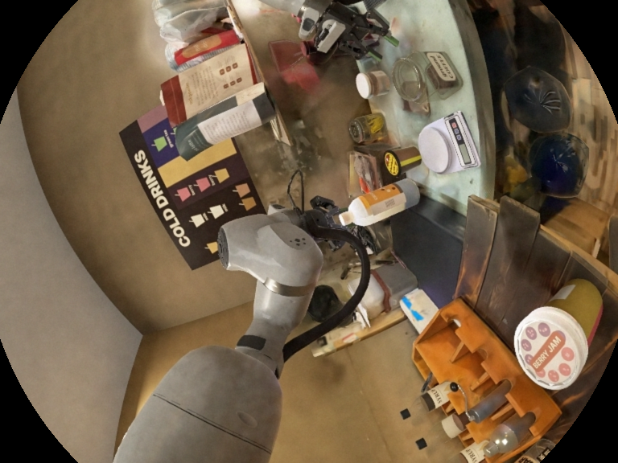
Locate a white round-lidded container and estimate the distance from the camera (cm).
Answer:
(550, 303), 16.8 cm

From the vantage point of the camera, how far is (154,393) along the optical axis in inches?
4.25

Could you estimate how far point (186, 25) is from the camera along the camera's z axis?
1.186ft

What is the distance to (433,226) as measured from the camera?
0.587 meters

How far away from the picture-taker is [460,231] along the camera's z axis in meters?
0.517

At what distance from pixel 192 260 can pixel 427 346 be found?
1.043 meters

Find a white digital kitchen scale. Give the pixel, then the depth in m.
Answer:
[445,144], 0.491 m

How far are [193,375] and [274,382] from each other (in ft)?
0.225

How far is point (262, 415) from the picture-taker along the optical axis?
4.73 inches

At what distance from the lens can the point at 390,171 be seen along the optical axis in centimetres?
72.8

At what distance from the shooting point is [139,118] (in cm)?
66.7

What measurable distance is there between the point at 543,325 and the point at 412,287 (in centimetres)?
68.6

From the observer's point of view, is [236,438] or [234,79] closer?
[236,438]

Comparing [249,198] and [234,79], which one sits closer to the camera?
[234,79]

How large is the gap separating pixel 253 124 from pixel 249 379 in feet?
1.779

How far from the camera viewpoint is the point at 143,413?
0.291 ft

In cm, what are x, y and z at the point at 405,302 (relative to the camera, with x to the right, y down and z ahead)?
(37.3, 27.4, 78.4)

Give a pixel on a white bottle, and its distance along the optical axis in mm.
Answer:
(388,198), 549 mm

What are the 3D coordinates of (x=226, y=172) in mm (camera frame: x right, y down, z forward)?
(-339, -243, 862)

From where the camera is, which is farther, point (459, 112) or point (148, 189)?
point (148, 189)
